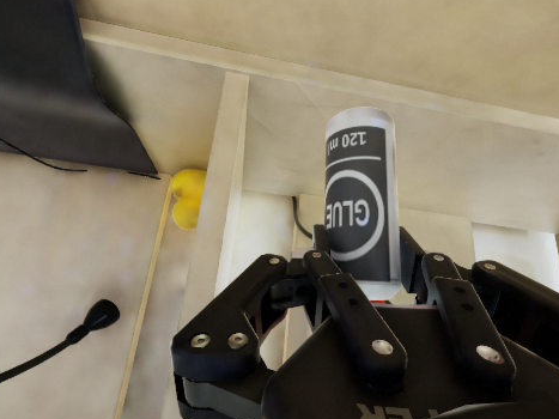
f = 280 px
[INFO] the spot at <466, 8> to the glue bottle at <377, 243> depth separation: 3 cm.
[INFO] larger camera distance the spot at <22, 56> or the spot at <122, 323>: The spot at <122, 323>.
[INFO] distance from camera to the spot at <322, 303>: 10 cm.
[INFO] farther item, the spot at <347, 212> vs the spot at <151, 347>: The spot at <151, 347>.
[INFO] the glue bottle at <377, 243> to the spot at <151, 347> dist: 39 cm.
